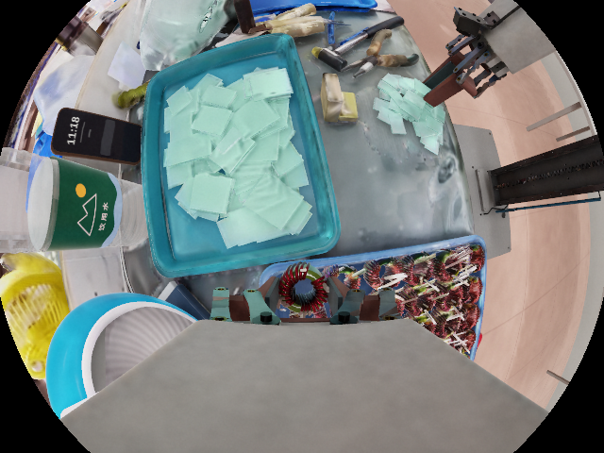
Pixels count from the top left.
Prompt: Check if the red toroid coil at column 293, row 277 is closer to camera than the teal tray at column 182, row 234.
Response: yep

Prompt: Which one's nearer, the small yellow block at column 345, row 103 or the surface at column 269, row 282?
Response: the surface at column 269, row 282

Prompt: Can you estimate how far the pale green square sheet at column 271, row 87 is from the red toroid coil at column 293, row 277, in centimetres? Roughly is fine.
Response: 25 centimetres

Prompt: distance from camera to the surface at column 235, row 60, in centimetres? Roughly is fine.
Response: 26 centimetres

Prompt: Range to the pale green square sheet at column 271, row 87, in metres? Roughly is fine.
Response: 0.25 metres

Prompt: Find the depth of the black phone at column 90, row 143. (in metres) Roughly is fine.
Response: 0.18 metres

